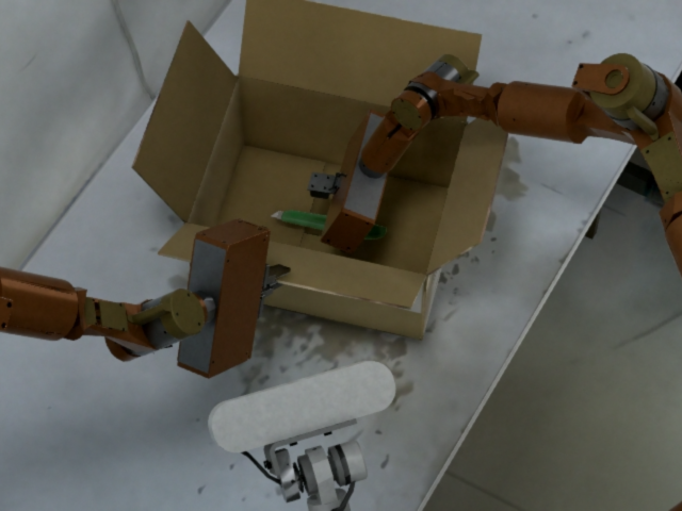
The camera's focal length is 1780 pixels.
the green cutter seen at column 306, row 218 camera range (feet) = 8
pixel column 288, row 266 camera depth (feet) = 7
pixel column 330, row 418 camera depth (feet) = 5
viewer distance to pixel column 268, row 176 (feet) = 8
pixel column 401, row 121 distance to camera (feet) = 7
